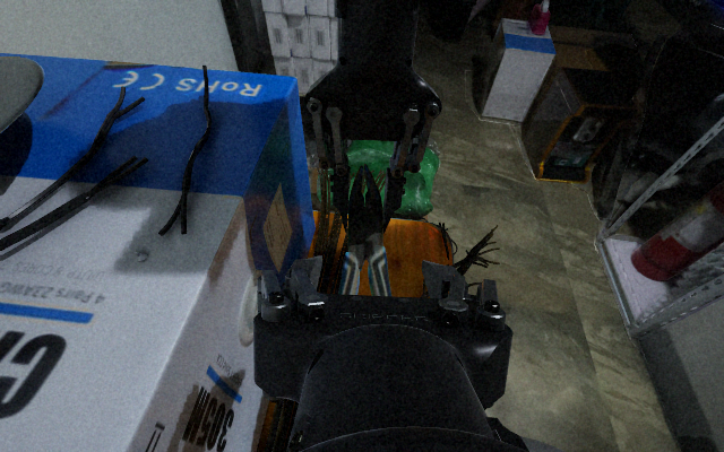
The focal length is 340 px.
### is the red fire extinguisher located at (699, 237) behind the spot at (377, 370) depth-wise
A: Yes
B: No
A: Yes

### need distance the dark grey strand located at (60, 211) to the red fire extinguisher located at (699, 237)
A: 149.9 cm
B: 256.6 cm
A: 149.9 cm

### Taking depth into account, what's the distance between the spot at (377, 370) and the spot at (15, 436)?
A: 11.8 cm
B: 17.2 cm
B: 17.2 cm

